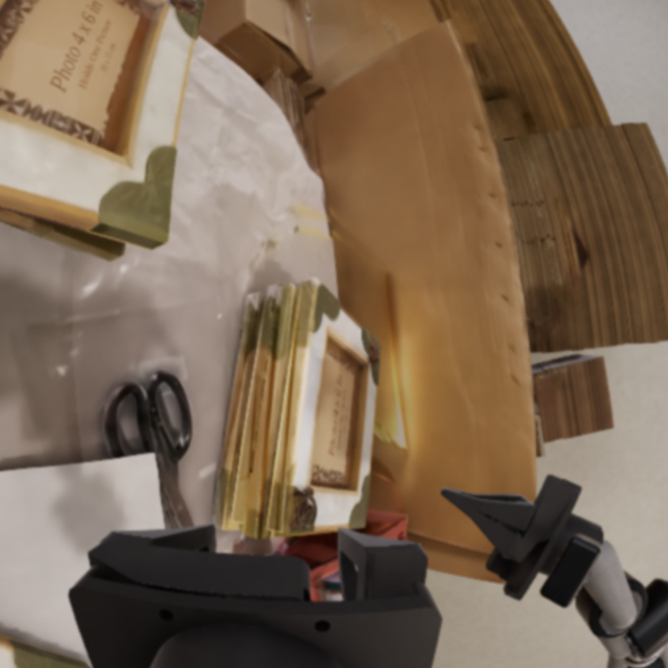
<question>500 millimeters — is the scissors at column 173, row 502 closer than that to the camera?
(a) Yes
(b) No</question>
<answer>(a) Yes</answer>
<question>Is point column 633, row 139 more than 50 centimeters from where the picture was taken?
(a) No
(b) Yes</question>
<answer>(b) Yes</answer>
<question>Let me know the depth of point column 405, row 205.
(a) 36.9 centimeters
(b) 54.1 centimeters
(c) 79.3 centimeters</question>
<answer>(b) 54.1 centimeters</answer>
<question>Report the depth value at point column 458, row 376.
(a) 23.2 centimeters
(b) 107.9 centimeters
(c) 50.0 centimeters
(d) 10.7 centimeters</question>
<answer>(c) 50.0 centimeters</answer>
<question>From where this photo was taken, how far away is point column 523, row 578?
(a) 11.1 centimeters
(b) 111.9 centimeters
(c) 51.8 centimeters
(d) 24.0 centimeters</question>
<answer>(d) 24.0 centimeters</answer>
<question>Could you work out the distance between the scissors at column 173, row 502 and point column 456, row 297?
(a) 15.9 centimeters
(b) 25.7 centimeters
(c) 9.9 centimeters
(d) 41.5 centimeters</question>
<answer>(d) 41.5 centimeters</answer>
